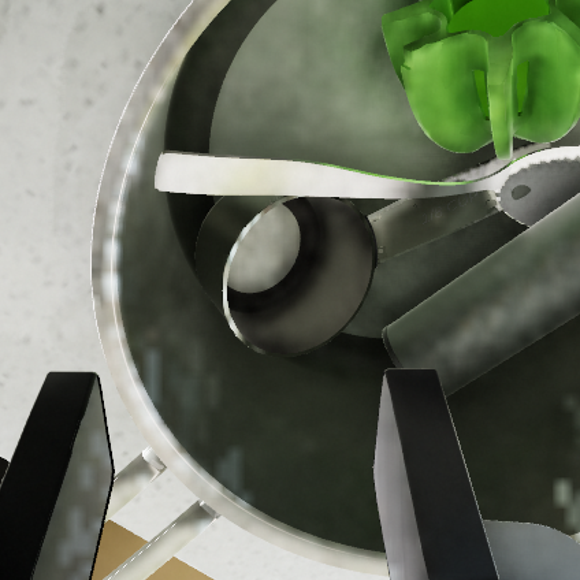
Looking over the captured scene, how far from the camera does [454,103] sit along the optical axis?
0.204m

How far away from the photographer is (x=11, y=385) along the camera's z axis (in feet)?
0.951

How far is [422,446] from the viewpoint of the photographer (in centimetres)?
8.9

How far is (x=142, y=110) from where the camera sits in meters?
0.140

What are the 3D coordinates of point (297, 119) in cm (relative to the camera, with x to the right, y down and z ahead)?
(0.2, -5.3, 24.0)

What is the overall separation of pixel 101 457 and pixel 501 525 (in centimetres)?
5.6

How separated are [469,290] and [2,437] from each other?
0.197 meters

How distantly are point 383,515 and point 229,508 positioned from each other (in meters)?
0.090

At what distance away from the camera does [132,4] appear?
0.230 m

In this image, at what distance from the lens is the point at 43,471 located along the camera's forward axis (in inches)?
3.33

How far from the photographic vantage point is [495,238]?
0.261m

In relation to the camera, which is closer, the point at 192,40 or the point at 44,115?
the point at 192,40

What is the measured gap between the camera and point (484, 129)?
0.715ft

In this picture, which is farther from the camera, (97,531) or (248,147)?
(248,147)

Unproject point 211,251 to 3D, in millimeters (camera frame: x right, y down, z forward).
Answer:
(-23, -11, 219)

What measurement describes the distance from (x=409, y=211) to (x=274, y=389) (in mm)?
72

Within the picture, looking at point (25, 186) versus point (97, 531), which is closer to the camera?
point (97, 531)
